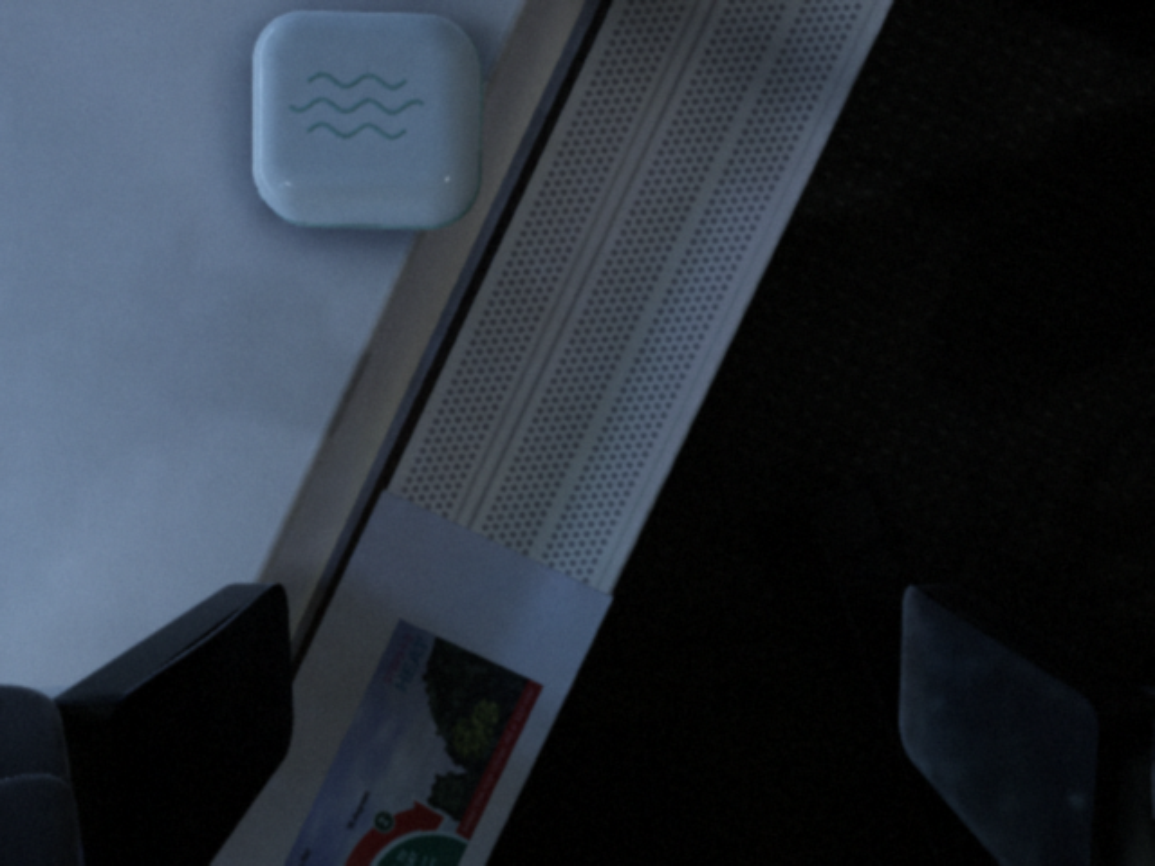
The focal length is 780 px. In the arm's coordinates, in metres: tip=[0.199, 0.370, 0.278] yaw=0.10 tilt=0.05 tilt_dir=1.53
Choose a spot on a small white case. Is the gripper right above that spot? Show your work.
Small white case: at (401, 78)
Where the gripper would land: (578, 468)
Error right in the picture ≈ -0.042 m
Error up in the picture ≈ 0.104 m
Picture right, in the arm's axes = (cos(yaw), sin(yaw)) = (cos(0.10), sin(0.10)) = (0.995, 0.100)
Picture up, in the arm's axes = (-sin(yaw), cos(yaw)) = (-0.100, 0.995)
Move = error right * picture right + error up * picture up = -0.042 * (0.995, 0.100) + 0.104 * (-0.100, 0.995) = (-0.052, 0.099) m
Goal = tip + move = (0.199, 0.370) + (-0.052, 0.099) = (0.147, 0.469) m
Length of the move = sqrt((-0.052)^2 + 0.099^2) = 0.112 m
Lined up (within 0.02 m)? 0.112 >= 0.02, so no
